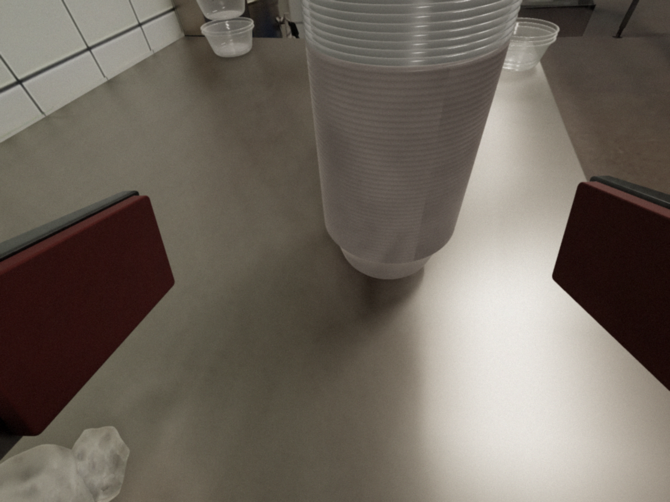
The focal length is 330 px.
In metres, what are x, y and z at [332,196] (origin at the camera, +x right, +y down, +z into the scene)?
(-0.002, -0.037, 0.226)

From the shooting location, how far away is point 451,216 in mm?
229

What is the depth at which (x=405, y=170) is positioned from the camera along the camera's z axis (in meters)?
0.183

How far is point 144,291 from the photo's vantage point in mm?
71

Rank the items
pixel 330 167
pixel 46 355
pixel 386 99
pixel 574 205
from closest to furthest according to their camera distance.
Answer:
pixel 46 355
pixel 574 205
pixel 386 99
pixel 330 167

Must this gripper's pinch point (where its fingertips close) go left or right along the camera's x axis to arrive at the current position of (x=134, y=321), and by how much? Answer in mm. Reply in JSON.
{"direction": "left", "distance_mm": 46}

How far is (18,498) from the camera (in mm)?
140

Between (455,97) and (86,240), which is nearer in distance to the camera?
(86,240)

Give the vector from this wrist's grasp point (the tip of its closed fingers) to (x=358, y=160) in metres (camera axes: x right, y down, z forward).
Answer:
(0.008, -0.048, 0.111)

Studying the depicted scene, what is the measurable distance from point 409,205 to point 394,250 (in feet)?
0.136

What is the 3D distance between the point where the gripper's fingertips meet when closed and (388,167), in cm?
11.8

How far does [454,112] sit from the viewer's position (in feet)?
0.534

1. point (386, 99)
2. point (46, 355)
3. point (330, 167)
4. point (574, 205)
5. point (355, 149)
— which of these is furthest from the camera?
point (330, 167)

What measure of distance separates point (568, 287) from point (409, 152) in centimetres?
12.0

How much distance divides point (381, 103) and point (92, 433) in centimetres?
22.7

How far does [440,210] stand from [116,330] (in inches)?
7.54

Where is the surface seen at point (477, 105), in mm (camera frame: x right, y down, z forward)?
(72, -74, 167)

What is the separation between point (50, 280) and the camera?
49 millimetres

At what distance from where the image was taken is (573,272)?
7.0 centimetres

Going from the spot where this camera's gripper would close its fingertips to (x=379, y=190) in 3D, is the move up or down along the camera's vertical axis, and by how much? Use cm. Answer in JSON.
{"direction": "up", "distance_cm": 3.3}

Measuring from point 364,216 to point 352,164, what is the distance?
1.51 inches

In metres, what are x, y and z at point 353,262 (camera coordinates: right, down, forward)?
(0.016, 0.010, 0.279)

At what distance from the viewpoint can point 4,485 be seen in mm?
144

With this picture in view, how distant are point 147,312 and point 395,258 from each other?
187 millimetres

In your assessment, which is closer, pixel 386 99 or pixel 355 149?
pixel 386 99

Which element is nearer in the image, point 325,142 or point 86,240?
point 86,240

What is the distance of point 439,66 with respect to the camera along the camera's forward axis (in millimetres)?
145
